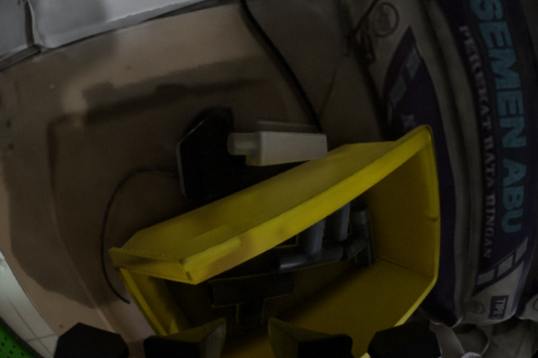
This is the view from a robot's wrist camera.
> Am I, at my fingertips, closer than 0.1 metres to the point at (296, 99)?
no
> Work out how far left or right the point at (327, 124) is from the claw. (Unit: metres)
right 0.073
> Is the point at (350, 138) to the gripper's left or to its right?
right
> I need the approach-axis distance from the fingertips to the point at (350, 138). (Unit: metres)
0.049
